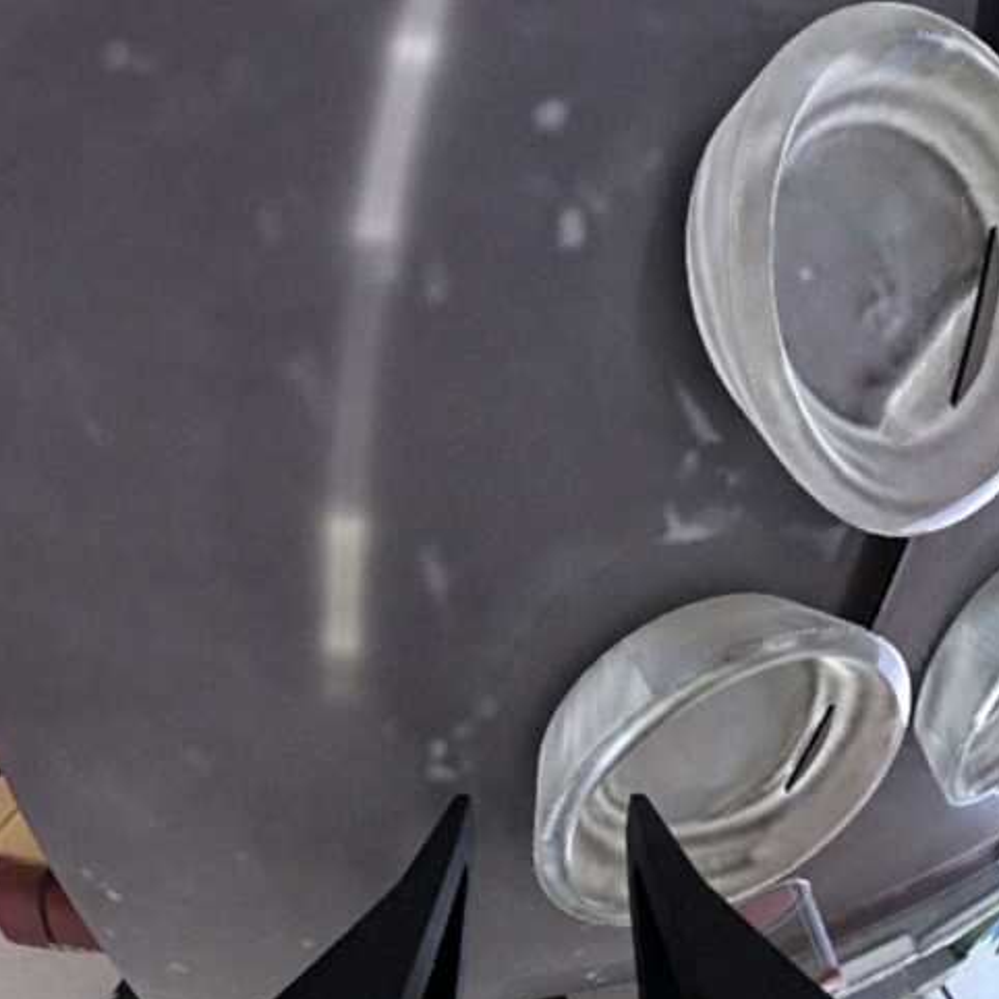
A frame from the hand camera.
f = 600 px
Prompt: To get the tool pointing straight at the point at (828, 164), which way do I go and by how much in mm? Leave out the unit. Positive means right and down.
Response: [55, -134]

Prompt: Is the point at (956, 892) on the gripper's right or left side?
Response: right

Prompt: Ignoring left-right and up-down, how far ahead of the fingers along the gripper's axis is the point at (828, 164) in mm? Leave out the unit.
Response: 33

